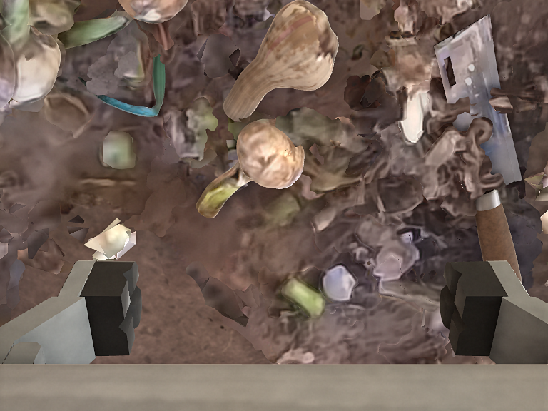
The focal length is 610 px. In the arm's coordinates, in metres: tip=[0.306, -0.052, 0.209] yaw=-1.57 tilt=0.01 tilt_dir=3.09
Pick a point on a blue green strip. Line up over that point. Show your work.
Blue green strip: pixel (157, 90)
Going straight down, the gripper lands at: (281, 43)
Gap right in the image ≈ -0.088 m
Gap up in the image ≈ -0.046 m
Image right, in the arm's axes = (cos(yaw), sin(yaw)) = (cos(-1.57), sin(-1.57)) = (0.001, -1.000)
Image up, in the arm's axes = (-sin(yaw), cos(yaw)) = (1.000, 0.001)
Move = gap right * image right + gap up * image up = -0.088 * (0.001, -1.000) + (-0.046) * (1.000, 0.001) = (-0.046, 0.088) m
Goal = tip + move = (0.306, -0.052) + (-0.046, 0.088) = (0.260, 0.036) m
Length of the move = sqrt((-0.046)^2 + 0.088^2) = 0.099 m
Already lined up (within 0.02 m)? 0.099 >= 0.02, so no
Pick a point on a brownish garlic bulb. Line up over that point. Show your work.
Brownish garlic bulb: pixel (276, 158)
Going straight down, the gripper lands at: (281, 43)
Gap right in the image ≈ -0.003 m
Gap up in the image ≈ -0.078 m
Image right, in the arm's axes = (cos(yaw), sin(yaw)) = (cos(-1.57), sin(-1.57)) = (0.001, -1.000)
Image up, in the arm's axes = (-sin(yaw), cos(yaw)) = (1.000, 0.001)
Move = gap right * image right + gap up * image up = -0.003 * (0.001, -1.000) + (-0.078) * (1.000, 0.001) = (-0.078, 0.003) m
Goal = tip + move = (0.306, -0.052) + (-0.078, 0.003) = (0.228, -0.049) m
Length of the move = sqrt((-0.078)^2 + 0.003^2) = 0.078 m
Already lined up (within 0.02 m)? 0.078 >= 0.02, so no
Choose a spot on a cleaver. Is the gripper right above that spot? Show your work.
Cleaver: pixel (471, 46)
Going straight down, the gripper lands at: (281, 43)
Gap right in the image ≈ 0.123 m
Gap up in the image ≈ -0.007 m
Image right, in the arm's axes = (cos(yaw), sin(yaw)) = (cos(-1.57), sin(-1.57)) = (0.001, -1.000)
Image up, in the arm's axes = (-sin(yaw), cos(yaw)) = (1.000, 0.001)
Move = gap right * image right + gap up * image up = 0.123 * (0.001, -1.000) + (-0.007) * (1.000, 0.001) = (-0.007, -0.123) m
Goal = tip + move = (0.306, -0.052) + (-0.007, -0.123) = (0.299, -0.175) m
Length of the move = sqrt((-0.007)^2 + (-0.123)^2) = 0.123 m
Lined up (within 0.02 m)? 0.123 >= 0.02, so no
